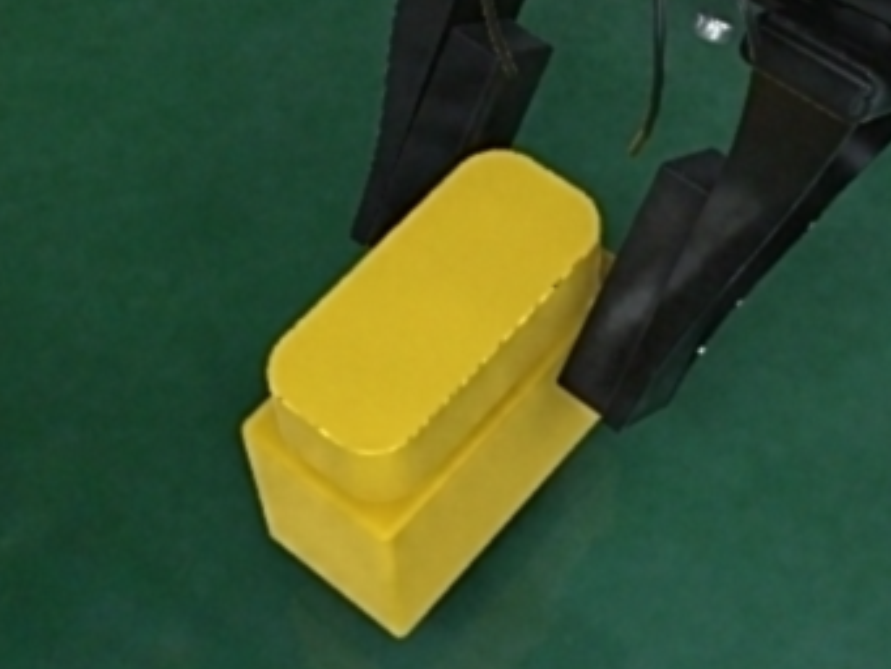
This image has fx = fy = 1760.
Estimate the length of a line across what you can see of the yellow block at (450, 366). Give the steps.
True span ≈ 7.9 cm
Edge pixels: (289, 548), (595, 204)
Span in the image = sqrt((595 - 289)^2 + (548 - 204)^2) = 460 px
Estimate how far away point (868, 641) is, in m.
0.307
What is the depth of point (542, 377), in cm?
28.1
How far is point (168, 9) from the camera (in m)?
0.400
